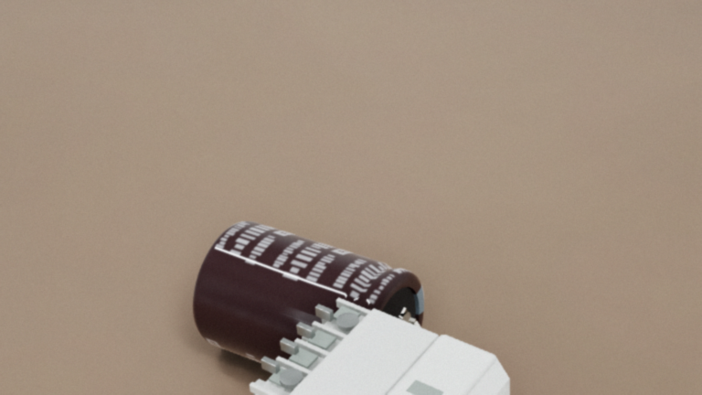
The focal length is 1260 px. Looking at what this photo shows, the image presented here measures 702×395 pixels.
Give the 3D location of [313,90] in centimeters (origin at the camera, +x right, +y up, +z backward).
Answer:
(-1.2, 3.5, -40.8)

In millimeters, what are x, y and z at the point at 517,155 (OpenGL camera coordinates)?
(49, 12, -368)

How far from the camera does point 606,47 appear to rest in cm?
42.9

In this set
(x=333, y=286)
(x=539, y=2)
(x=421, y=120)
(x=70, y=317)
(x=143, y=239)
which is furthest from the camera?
(x=539, y=2)

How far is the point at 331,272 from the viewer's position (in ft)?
0.885

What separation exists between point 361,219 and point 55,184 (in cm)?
9.1

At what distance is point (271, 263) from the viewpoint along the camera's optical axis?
275mm

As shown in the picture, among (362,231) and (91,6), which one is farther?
(91,6)

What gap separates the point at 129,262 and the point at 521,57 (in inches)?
6.43

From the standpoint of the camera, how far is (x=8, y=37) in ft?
1.476

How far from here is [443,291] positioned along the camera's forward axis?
0.313 metres

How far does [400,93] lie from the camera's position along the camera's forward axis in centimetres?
40.4

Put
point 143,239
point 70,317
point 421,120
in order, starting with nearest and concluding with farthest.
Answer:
point 70,317
point 143,239
point 421,120

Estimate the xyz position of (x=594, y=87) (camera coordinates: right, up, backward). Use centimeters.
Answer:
(7.8, 3.5, -40.4)

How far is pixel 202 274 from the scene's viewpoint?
11.00 inches

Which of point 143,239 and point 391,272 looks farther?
point 143,239

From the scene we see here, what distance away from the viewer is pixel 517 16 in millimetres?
452

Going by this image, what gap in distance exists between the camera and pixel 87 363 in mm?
293

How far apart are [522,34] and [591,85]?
44 mm

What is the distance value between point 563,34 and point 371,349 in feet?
0.758

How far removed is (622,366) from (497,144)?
10.4cm

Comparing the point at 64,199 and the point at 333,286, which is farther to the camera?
the point at 64,199

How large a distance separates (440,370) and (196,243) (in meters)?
0.120
